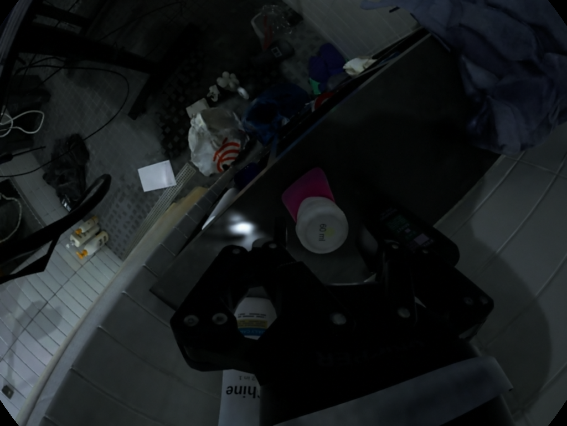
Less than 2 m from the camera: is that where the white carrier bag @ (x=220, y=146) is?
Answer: yes
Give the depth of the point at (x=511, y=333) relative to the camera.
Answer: 11.5 cm
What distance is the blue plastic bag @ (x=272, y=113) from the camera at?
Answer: 95.0 cm
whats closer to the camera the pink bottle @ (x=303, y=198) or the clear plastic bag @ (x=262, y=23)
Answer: the pink bottle
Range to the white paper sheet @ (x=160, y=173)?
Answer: 115.6 cm
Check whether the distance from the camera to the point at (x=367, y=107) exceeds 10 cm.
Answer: yes
